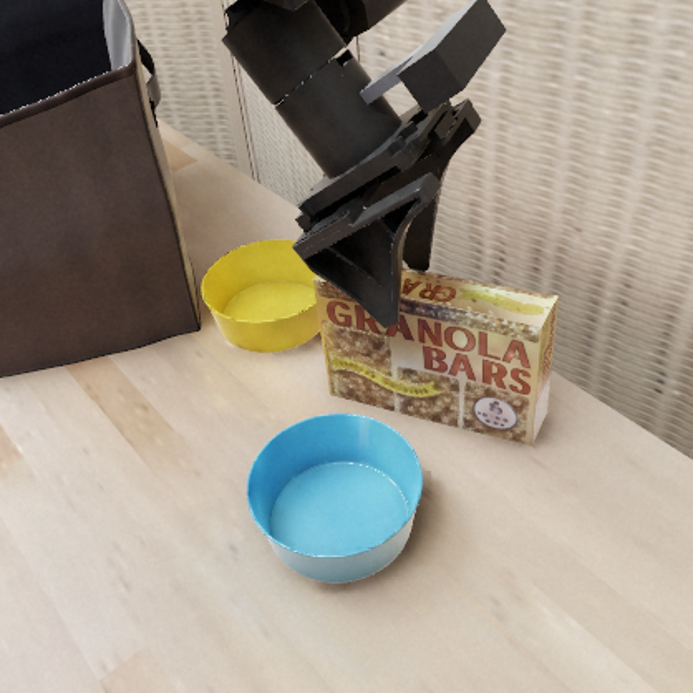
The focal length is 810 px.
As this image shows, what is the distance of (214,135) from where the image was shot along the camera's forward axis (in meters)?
1.247

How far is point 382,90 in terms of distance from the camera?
1.477 feet

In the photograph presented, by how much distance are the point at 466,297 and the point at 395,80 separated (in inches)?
6.33

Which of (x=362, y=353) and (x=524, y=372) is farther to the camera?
(x=362, y=353)

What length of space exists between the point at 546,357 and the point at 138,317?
0.347 m

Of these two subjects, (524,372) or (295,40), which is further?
(524,372)

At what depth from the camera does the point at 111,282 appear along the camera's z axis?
661 mm

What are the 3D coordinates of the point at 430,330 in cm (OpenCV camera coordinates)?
(5.8, -1.1, 56.0)

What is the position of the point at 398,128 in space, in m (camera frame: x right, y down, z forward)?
(0.031, -0.129, 0.472)

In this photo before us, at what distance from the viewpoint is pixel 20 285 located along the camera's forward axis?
0.640 metres

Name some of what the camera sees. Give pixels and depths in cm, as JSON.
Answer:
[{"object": "blue bowl", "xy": [365, 491], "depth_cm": 57.9}]

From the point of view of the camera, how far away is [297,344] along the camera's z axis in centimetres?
69.3

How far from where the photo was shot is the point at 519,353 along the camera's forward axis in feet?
1.773

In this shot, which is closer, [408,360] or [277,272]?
[408,360]

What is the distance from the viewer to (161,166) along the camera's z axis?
0.622 meters

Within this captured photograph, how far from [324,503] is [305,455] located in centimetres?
3.7

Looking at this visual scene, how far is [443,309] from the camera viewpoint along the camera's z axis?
0.541 metres

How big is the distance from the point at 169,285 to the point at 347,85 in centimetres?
29.3
